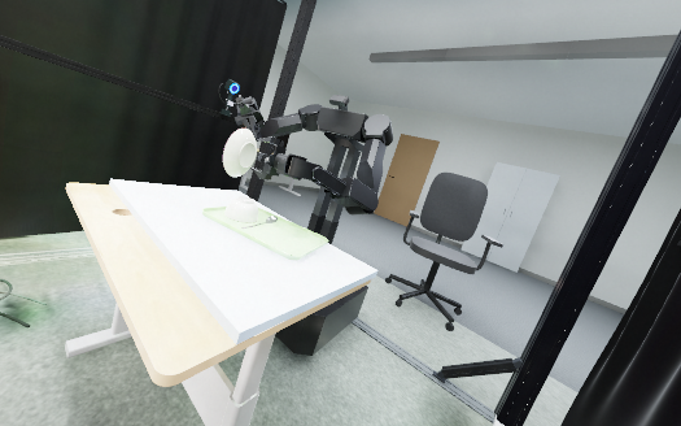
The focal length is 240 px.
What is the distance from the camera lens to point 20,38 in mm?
973

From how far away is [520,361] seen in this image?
1218mm

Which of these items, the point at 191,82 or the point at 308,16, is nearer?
the point at 191,82

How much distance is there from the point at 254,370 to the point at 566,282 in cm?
126.0

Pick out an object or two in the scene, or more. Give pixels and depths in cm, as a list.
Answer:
- green tray [300, 239]: 82.3 cm
- bowl [239, 207]: 78.3 cm
- beige plate [232, 162]: 79.5 cm

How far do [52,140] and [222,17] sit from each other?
1413 millimetres

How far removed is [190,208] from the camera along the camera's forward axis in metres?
0.76

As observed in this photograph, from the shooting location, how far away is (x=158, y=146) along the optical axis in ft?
5.51

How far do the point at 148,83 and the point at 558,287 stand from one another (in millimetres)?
2560

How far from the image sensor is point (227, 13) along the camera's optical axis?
5.658 ft

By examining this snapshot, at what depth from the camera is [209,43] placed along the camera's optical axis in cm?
169.4

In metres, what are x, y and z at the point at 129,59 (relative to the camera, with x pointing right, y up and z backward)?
(-1.326, 0.956, -1.332)

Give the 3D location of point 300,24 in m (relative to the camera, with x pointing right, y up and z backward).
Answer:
(-0.339, 1.501, -1.795)

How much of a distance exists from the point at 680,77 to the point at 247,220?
1.63 metres

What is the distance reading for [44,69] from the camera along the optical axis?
41.94 inches

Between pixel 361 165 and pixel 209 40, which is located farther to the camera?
pixel 209 40

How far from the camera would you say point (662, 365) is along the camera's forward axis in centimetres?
89.5
